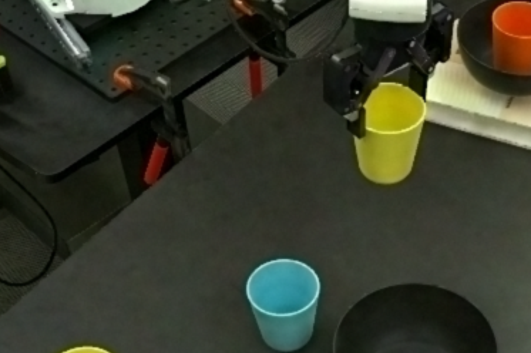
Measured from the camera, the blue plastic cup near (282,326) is 100.7 centimeters away.
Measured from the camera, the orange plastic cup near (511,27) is 128.7 centimeters away.
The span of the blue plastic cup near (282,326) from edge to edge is 7.2 centimeters.
